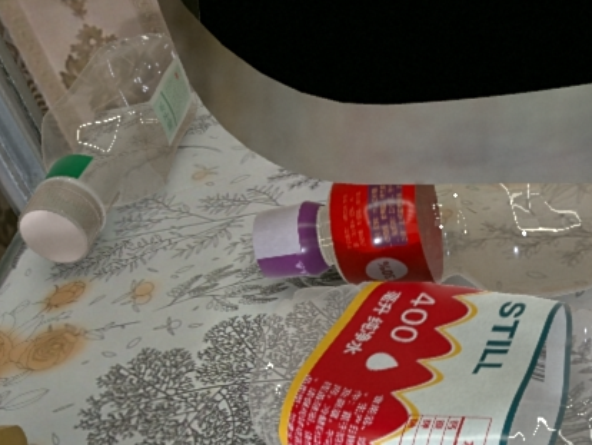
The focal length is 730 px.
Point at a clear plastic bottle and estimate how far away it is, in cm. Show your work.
Position in the image: (123, 149)
Edges: (70, 87), (169, 168)
Size in pixels = sqrt((169 - 70)^2 + (168 - 87)^2) = 128 px
True size: about 7.2 cm
Distance from the camera = focal length * true size / size in pixels = 730 * 7.2 / 128 = 41.1 cm
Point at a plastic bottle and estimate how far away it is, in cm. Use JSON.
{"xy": [439, 385], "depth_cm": 21.1}
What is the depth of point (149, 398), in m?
0.30
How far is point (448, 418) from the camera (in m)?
0.20
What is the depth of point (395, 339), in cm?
23.6
